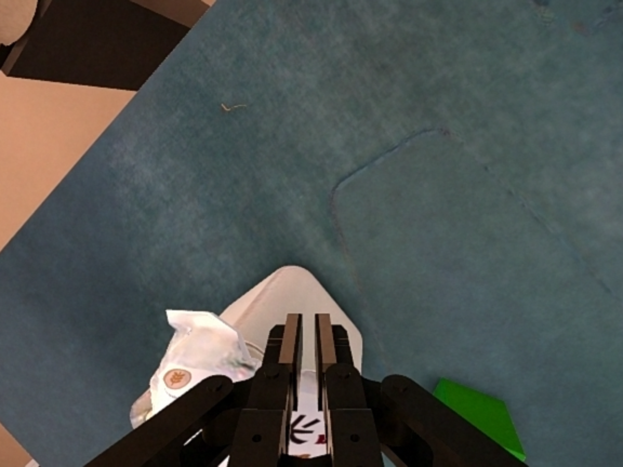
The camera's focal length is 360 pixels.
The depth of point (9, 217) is one hundred forty centimetres.
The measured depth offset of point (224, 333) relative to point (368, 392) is four centimetres.
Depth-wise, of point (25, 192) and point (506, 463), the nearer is point (506, 463).
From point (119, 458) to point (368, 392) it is seven centimetres.
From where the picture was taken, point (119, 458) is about nine centimetres away.
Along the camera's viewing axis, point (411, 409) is eleven centimetres out.
